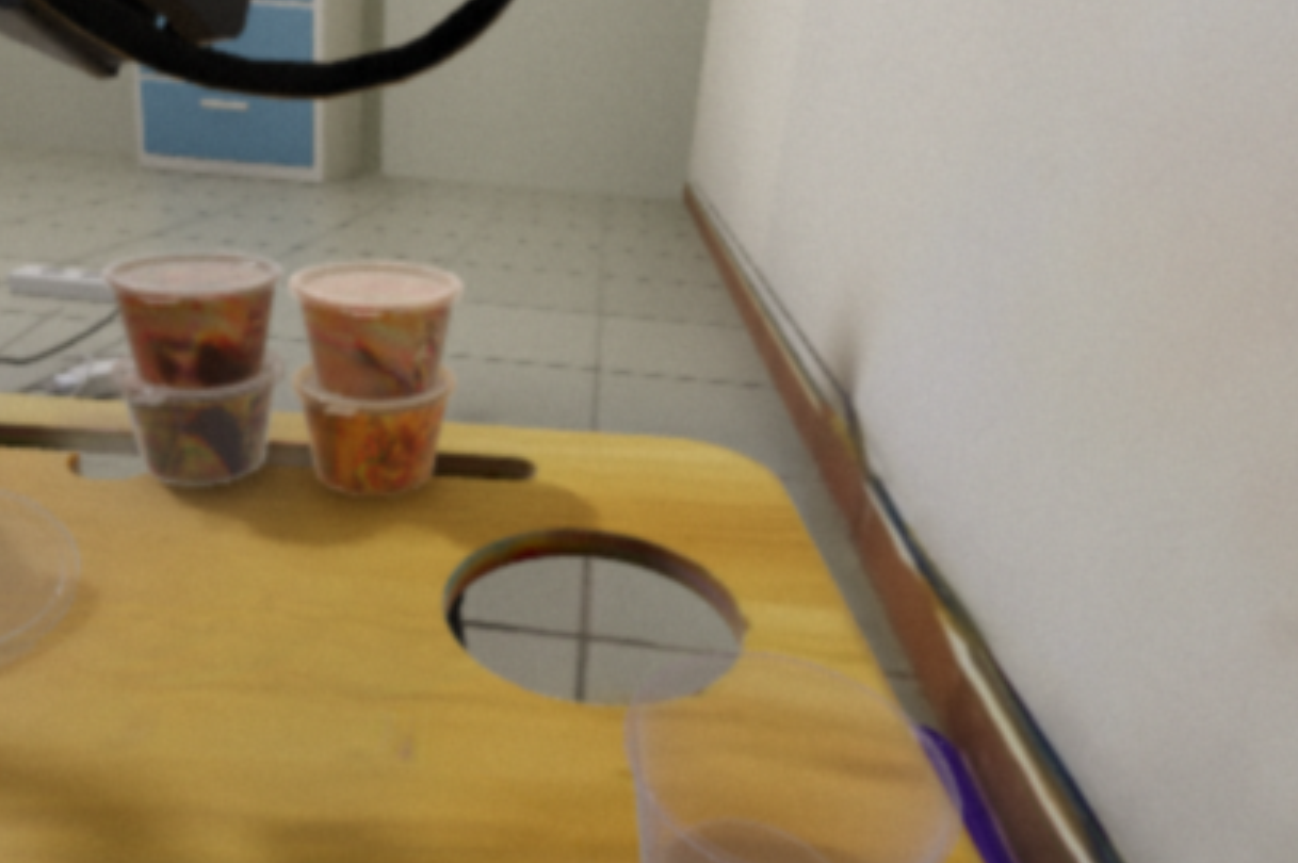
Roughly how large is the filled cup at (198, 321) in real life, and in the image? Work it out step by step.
Physical size ≈ 4.2 cm
Edge pixels: (122, 321), (268, 321)
Size in the image = 268 - 122 = 146 px
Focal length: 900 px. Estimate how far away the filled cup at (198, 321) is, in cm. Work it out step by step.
Distance = focal length · physical size / size in the image = 900 · 4.2 / 146 = 25.9 cm
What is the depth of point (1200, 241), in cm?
36.7
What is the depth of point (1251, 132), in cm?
34.4
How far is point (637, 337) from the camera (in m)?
1.338
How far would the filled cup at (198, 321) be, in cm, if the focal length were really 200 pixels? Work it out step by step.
Distance = focal length · physical size / size in the image = 200 · 4.2 / 146 = 5.8 cm
